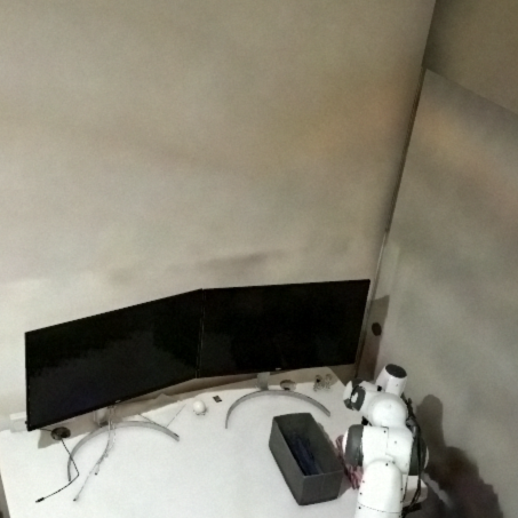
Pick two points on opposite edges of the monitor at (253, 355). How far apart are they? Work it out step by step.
Real span: about 61.1 cm
Edge pixels: (196, 359), (356, 350)
Span in the image = sqrt((356 - 196)^2 + (359 - 350)^2) = 160 px
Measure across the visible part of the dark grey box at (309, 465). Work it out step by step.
Real span: about 32.5 cm
Edge pixels: (284, 415), (328, 501)
Span in the image = sqrt((328 - 284)^2 + (501 - 415)^2) = 97 px
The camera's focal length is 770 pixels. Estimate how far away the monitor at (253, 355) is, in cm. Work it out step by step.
Distance = focal length * real span / span in the image = 770 * 61.1 / 160 = 294.0 cm
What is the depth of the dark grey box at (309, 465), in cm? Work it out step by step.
Distance = focal length * real span / span in the image = 770 * 32.5 / 97 = 258.0 cm
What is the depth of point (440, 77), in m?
2.657
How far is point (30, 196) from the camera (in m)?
2.317
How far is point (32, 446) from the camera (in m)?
2.613
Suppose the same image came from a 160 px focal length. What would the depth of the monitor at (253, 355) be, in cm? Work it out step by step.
Distance = focal length * real span / span in the image = 160 * 61.1 / 160 = 61.1 cm
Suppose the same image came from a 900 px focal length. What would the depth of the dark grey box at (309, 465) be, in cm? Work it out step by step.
Distance = focal length * real span / span in the image = 900 * 32.5 / 97 = 301.5 cm
